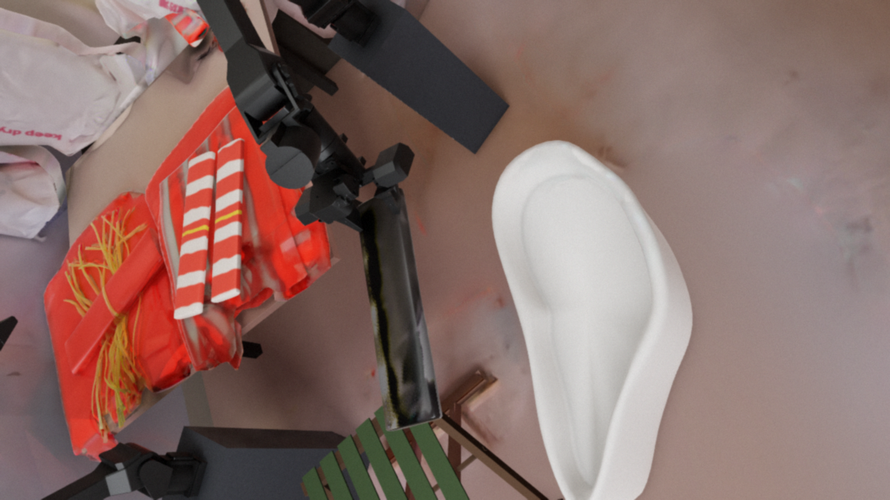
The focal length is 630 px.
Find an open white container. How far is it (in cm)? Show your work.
Position in the image: (622, 306)
Edges: (562, 141), (644, 486)
Size in pixels = √((644 - 562)² + (486 - 141)²) = 355 px
Real size ≈ 59.9 cm
Depth = focal length · real size / size in pixels = 630 · 59.9 / 355 = 106.3 cm
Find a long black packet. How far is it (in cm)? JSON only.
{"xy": [398, 260], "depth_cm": 86.5}
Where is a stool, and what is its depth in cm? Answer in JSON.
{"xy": [326, 489], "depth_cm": 116.4}
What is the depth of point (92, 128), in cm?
169.5
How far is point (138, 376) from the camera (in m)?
1.285
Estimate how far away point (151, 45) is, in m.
1.716
